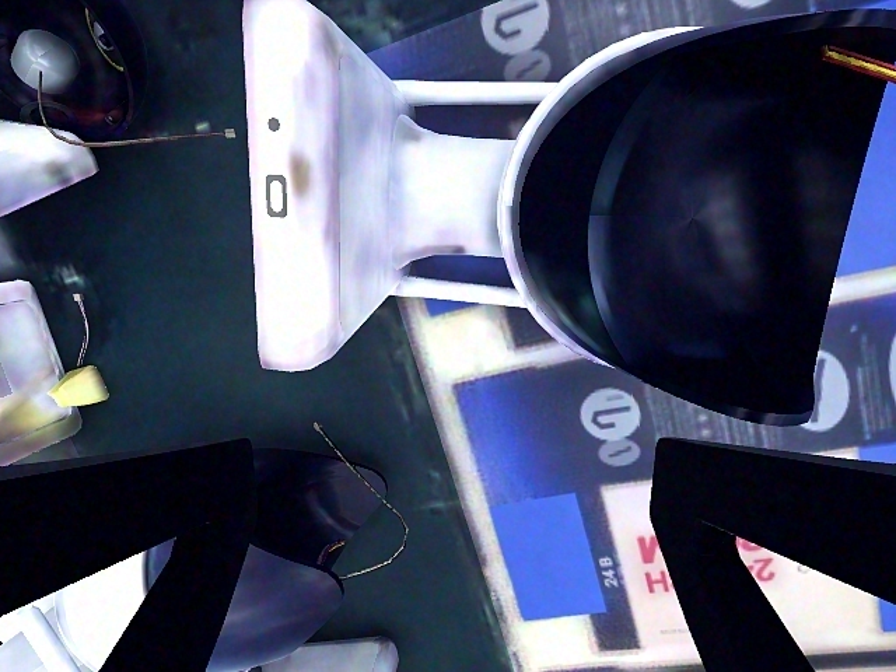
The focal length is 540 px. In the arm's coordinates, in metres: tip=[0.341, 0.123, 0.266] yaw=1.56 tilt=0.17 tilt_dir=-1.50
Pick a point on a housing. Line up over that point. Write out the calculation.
Housing: pixel (625, 199)
Where the gripper would land: (517, 276)
Offset right in the image ~ 0.036 m
Offset up in the image ~ 0.041 m
Image right, in the arm's axes = (cos(yaw), sin(yaw)) = (cos(1.56), sin(1.56)) = (0.011, 1.000)
Image up, in the arm's axes = (-sin(yaw), cos(yaw)) = (-1.000, 0.011)
Move = offset right * image right + offset up * image up = 0.036 * (0.011, 1.000) + 0.041 * (-1.000, 0.011) = (-0.041, 0.036) m
Goal = tip + move = (0.341, 0.123) + (-0.041, 0.036) = (0.300, 0.159) m
Distance to move = sqrt((-0.041)**2 + 0.036**2) = 0.055 m
Lined up to begin with (within 0.02 m)? 0.055 >= 0.02, so no
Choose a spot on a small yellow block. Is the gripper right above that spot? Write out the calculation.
Small yellow block: pixel (90, 387)
Where the gripper would land: (517, 276)
Offset right in the image ~ -0.261 m
Offset up in the image ~ -0.076 m
Image right, in the arm's axes = (cos(yaw), sin(yaw)) = (cos(1.56), sin(1.56)) = (0.011, 1.000)
Image up, in the arm's axes = (-sin(yaw), cos(yaw)) = (-1.000, 0.011)
Move = offset right * image right + offset up * image up = -0.261 * (0.011, 1.000) + (-0.076) * (-1.000, 0.011) = (0.073, -0.262) m
Goal = tip + move = (0.341, 0.123) + (0.073, -0.262) = (0.414, -0.139) m
Distance to move = sqrt(0.073**2 + (-0.262)**2) = 0.272 m
Lined up (within 0.02 m)? 0.272 >= 0.02, so no
